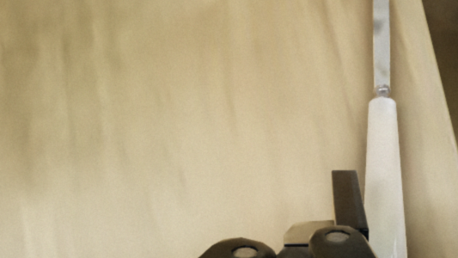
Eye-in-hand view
The along-axis distance from the fingertips to the spoon at x=380, y=137 works out to 21 mm.
Along the camera's viewing axis, the surface at x=31, y=45 is 205 mm out.
Along the tool axis, the surface at x=155, y=213 sits beyond the tool tip by 16 mm.
